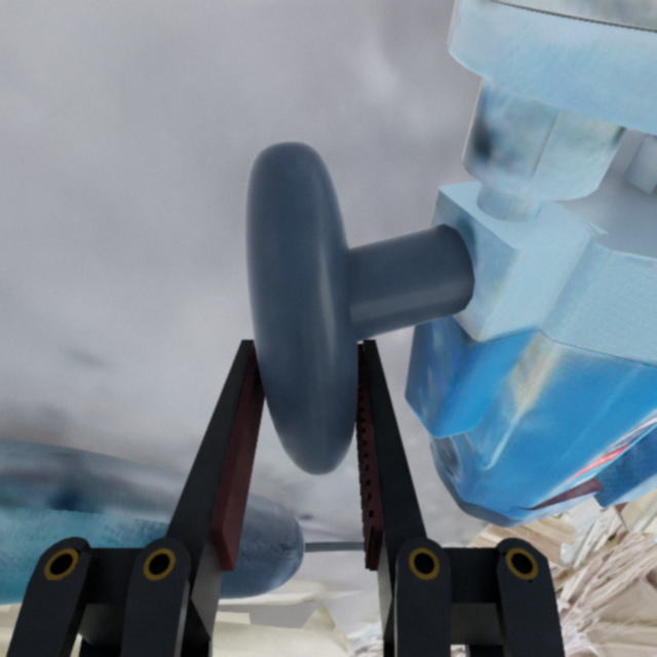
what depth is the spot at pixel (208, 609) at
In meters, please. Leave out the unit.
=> 0.092
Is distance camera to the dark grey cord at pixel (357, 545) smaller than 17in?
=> yep
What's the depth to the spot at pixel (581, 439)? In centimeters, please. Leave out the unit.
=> 15.7
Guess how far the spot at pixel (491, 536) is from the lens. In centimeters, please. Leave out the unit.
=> 172.4
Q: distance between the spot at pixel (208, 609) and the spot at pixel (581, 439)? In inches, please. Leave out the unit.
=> 5.6
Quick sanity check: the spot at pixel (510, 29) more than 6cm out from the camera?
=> yep
